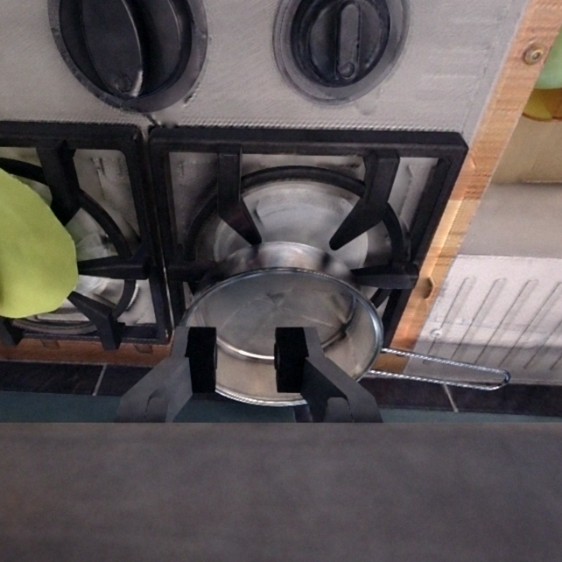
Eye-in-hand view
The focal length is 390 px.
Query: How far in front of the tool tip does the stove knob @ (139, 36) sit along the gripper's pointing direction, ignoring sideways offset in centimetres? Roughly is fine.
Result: Approximately 4 centimetres.
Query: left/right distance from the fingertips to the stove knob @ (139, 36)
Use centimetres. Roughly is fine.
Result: Left: 4 centimetres.
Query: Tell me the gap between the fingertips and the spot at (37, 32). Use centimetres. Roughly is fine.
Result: Approximately 14 centimetres.
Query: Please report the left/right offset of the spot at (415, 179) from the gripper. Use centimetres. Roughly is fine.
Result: Right: 8 centimetres.
